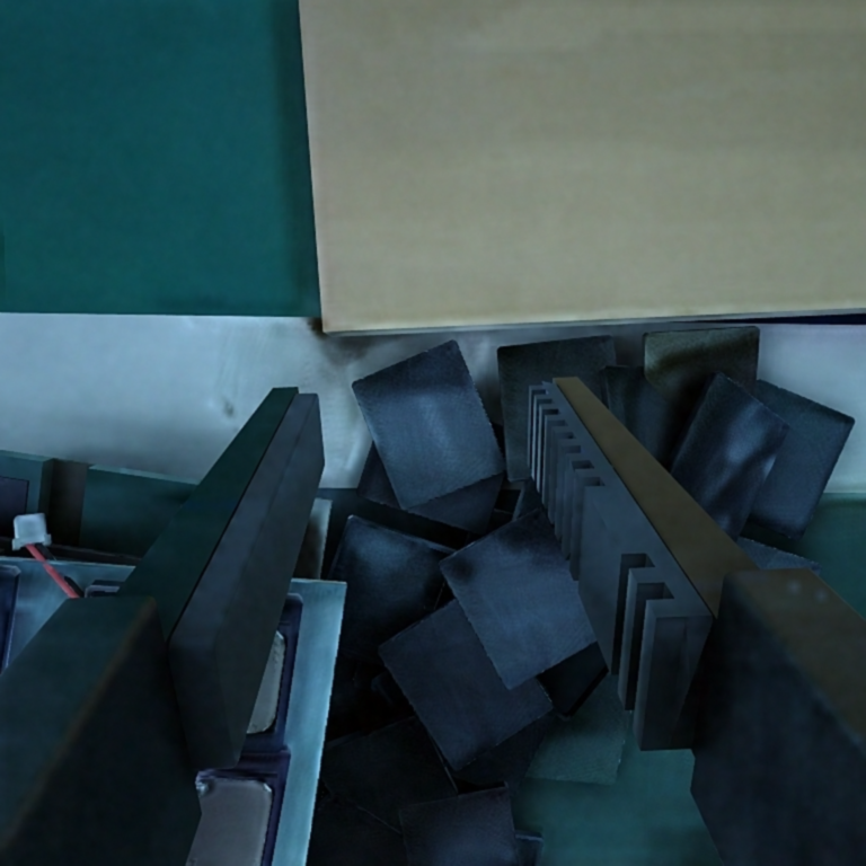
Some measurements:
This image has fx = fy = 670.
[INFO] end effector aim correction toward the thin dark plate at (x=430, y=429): right by 0.1 inches, down by 0.7 inches
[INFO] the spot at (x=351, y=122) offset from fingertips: left by 0.6 inches, up by 1.7 inches, forward by 2.4 inches
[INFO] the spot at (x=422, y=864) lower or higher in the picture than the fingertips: lower
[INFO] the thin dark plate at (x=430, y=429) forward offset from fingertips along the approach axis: 1.8 inches
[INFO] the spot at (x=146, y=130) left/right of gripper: left
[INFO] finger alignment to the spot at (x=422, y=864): left by 0.0 inches, down by 4.5 inches
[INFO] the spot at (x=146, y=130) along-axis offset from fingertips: 2.9 inches
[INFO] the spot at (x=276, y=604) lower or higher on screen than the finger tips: lower
